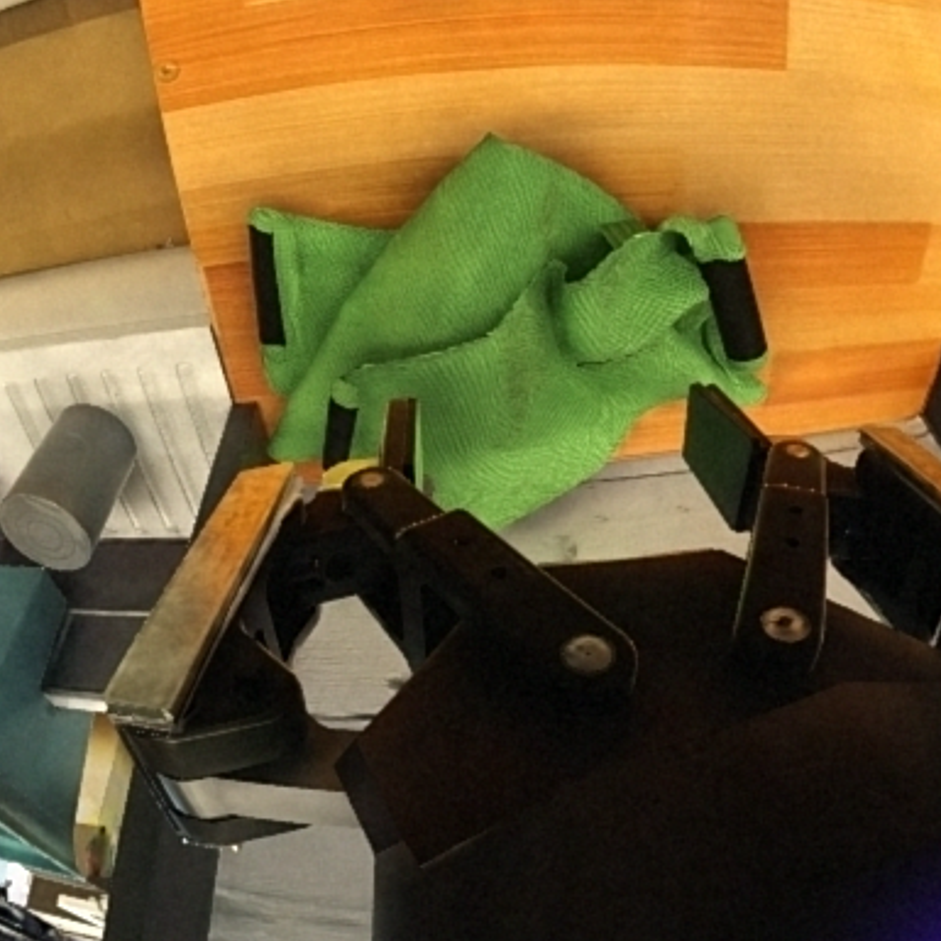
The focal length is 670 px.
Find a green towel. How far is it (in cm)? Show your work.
Location: (553, 294)
Edge pixels: (287, 398), (745, 250)
Size in pixels = √((745 - 287)² + (398 - 250)²) = 481 px
Real size ≈ 17.6 cm
Depth = focal length × real size / size in pixels = 670 × 17.6 / 481 = 24.5 cm
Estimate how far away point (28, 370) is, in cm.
26.0
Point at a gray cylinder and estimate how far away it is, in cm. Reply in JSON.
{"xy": [57, 521], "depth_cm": 22.6}
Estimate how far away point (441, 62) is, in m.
0.201
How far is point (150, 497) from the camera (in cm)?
30.2
